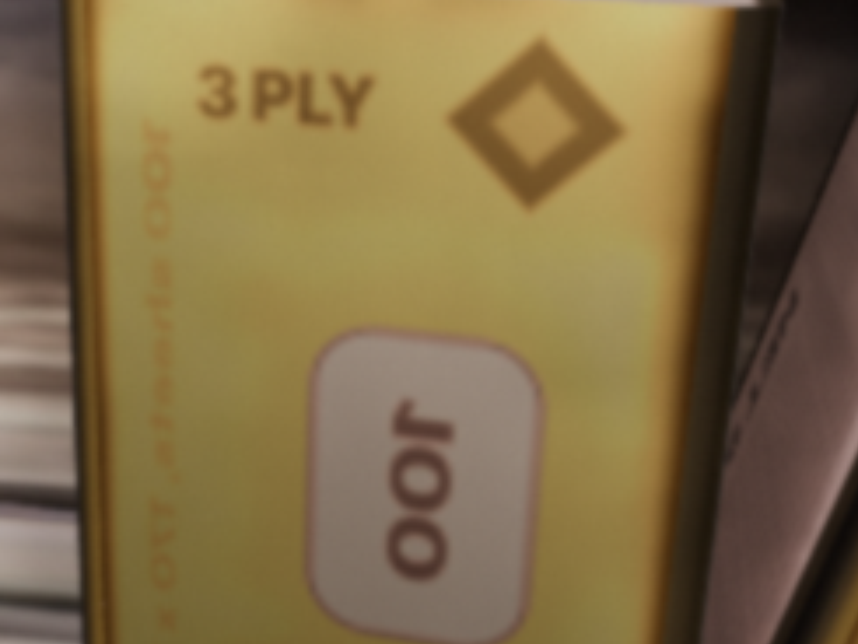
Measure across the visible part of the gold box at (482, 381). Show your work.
Real span ~ 6.8 cm
Edges: (74, 381), (735, 381)
Span in the image = 735 - 74 = 661 px
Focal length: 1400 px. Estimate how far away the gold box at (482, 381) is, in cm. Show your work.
Depth = focal length * real span / span in the image = 1400 * 6.8 / 661 = 14.4 cm
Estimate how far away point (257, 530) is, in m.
0.152
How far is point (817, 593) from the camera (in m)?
0.140
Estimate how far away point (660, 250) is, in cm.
13.1
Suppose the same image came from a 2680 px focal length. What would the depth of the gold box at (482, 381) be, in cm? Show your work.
Depth = focal length * real span / span in the image = 2680 * 6.8 / 661 = 27.6 cm
